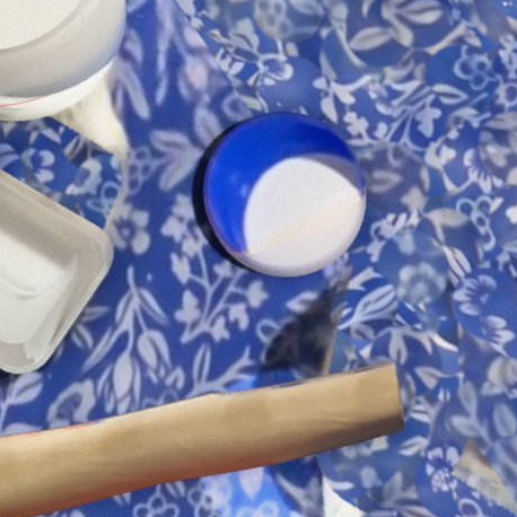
Q1. Would you mind estimating how wide the blue-and-white lid is? (in m) Just the number.
A1. 0.07

Q2. How far away from the viewer does the white jar @ (31,0) sit? (in m) Just the number.
A2. 1.31

Q3. How far are the white jar @ (31,0) and the blue-and-white lid @ (260,210) from each other? (in m) Just the number.
A3. 0.17

Q4. How far from the camera would you say the long brown rod is? (in m) Just the number.
A4. 1.38

